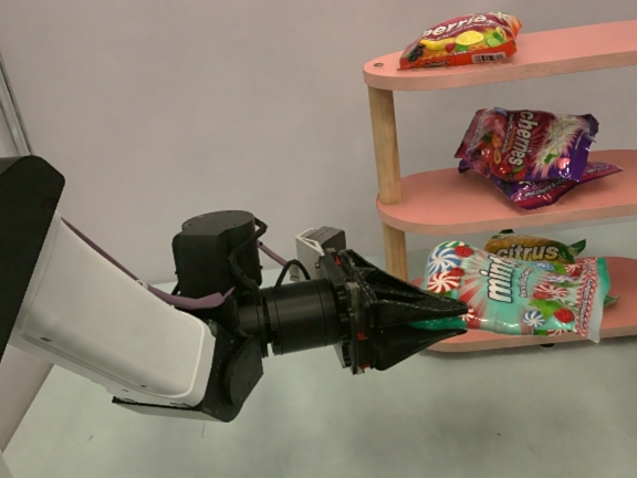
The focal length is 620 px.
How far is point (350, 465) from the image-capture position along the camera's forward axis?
65.9 centimetres

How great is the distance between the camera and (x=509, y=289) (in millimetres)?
507

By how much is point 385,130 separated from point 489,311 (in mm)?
314

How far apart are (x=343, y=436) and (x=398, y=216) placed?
263 millimetres

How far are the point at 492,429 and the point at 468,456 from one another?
0.048 metres

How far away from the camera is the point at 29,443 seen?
76.2 centimetres

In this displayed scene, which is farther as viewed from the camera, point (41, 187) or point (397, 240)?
point (397, 240)

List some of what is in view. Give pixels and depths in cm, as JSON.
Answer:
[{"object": "purple candy bag", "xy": [497, 134], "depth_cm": 74.5}, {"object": "teal candy bag", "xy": [490, 279], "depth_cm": 52.1}]

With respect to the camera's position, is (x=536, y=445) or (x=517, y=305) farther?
(x=536, y=445)

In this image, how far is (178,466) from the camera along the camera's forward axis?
692 mm

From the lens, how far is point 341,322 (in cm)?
47.9

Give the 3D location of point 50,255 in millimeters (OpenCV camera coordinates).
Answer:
(-115, 7, 268)

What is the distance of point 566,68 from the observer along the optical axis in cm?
62.8

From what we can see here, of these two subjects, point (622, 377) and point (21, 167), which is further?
point (622, 377)

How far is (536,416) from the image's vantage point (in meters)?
0.686

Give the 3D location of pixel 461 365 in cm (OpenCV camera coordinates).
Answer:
(18.1, 16.0, 78.2)

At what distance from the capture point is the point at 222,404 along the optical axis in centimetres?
42.0

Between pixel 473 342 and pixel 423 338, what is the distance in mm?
312
